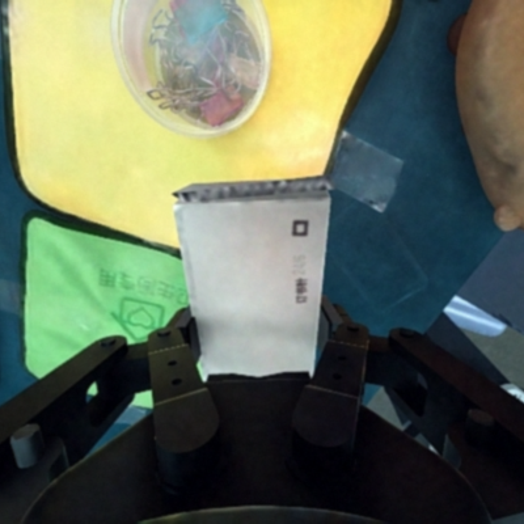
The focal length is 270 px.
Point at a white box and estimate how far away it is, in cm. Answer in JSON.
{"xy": [245, 325], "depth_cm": 12.6}
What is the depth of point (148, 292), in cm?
33.1
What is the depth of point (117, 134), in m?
0.251
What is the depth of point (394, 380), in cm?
10.1
